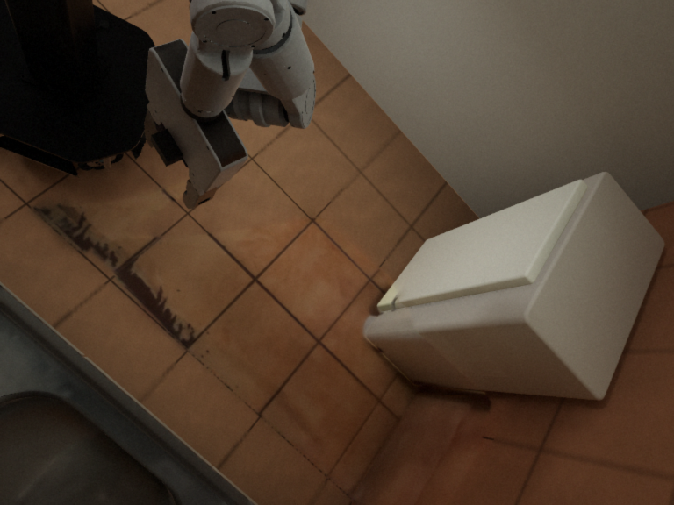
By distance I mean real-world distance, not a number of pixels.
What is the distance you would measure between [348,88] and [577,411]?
162.7 cm

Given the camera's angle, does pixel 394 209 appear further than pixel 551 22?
Yes

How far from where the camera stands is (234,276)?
5.500 feet

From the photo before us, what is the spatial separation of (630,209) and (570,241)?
33.0 cm

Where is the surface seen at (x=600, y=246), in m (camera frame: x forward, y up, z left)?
(1.286, 0.017, -0.768)

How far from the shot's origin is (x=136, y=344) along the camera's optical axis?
58.52 inches

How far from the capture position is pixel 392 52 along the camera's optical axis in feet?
6.216

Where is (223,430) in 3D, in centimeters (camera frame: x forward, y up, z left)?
(154.1, -62.0, 39.7)

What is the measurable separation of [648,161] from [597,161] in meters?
0.162

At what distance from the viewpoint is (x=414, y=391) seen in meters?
1.892

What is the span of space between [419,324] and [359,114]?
109.1 centimetres

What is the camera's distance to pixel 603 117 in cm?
155.1

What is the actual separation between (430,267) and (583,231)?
596 millimetres

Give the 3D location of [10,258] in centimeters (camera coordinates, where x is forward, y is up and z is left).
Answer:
(139.1, -1.8, 103.0)

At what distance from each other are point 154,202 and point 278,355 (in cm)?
73.0

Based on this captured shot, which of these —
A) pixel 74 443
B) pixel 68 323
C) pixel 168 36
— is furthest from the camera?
pixel 168 36

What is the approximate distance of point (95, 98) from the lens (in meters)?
1.349

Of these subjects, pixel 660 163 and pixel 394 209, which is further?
pixel 394 209

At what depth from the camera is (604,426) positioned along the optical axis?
1.125 m

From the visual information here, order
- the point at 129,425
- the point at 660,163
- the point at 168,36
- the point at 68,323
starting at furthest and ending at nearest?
the point at 168,36 > the point at 660,163 > the point at 68,323 > the point at 129,425

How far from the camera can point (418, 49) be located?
1.811 metres

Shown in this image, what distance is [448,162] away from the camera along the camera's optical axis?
213.6cm

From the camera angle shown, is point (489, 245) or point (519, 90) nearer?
point (489, 245)
